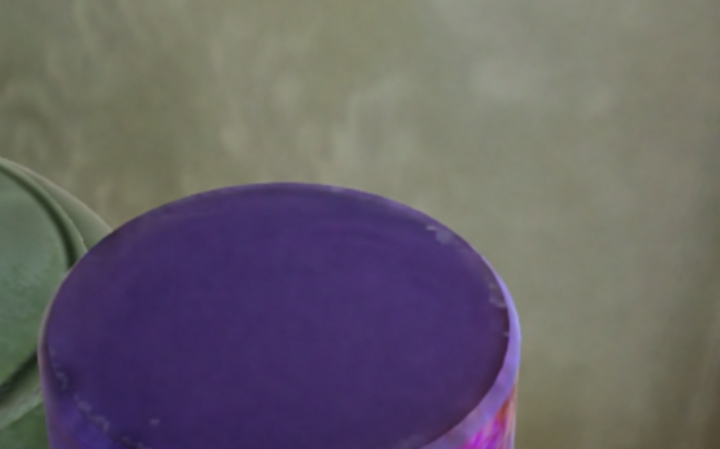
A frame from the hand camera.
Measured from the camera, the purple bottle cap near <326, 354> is 0.144 m away.
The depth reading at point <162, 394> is 0.139 m.
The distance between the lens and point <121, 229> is 0.159 m.
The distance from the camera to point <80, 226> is 0.294 m.
